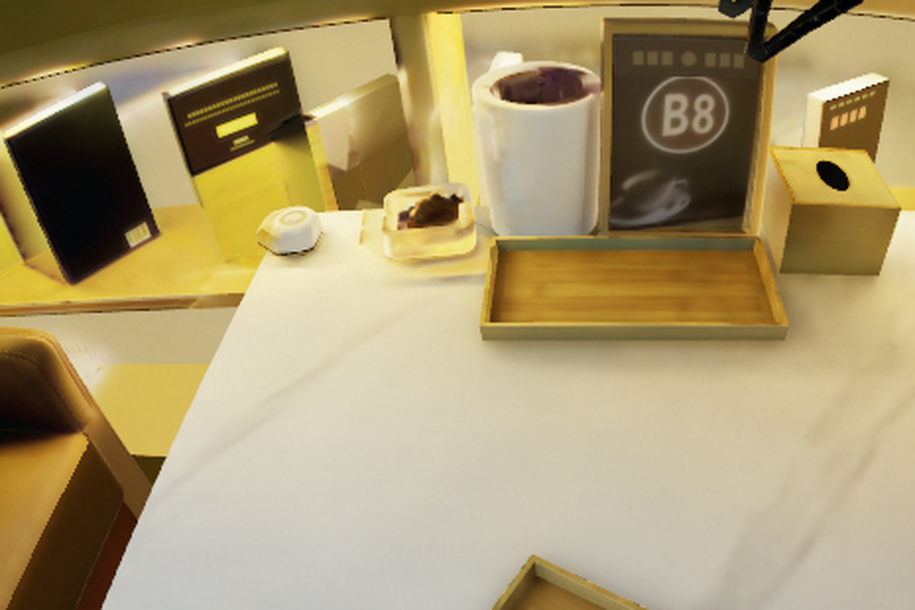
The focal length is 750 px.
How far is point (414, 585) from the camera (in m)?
0.499
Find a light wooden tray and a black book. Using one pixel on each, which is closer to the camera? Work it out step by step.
Light wooden tray: at (675, 298), depth ~ 67.9 cm
Black book: at (73, 213), depth ~ 101.7 cm
Depths: 67.9 < 101.7
Closer: light wooden tray
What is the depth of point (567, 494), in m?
0.540
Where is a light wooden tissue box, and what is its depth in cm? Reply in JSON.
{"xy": [803, 201], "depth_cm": 64.0}
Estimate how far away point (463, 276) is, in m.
0.751
